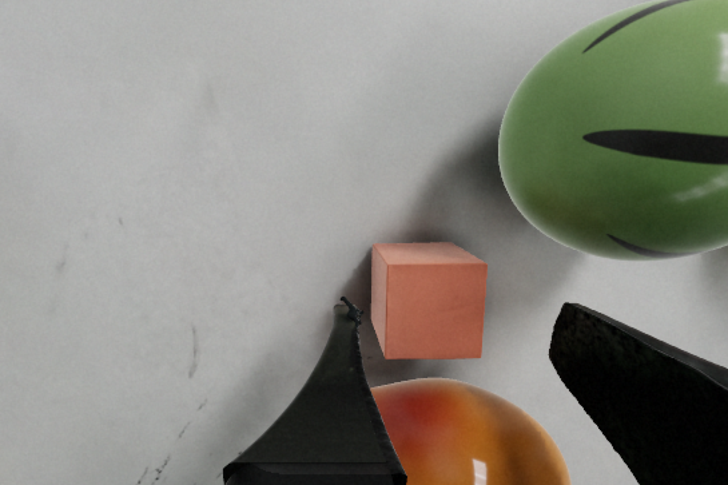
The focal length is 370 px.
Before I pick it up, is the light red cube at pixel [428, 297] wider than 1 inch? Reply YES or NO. YES
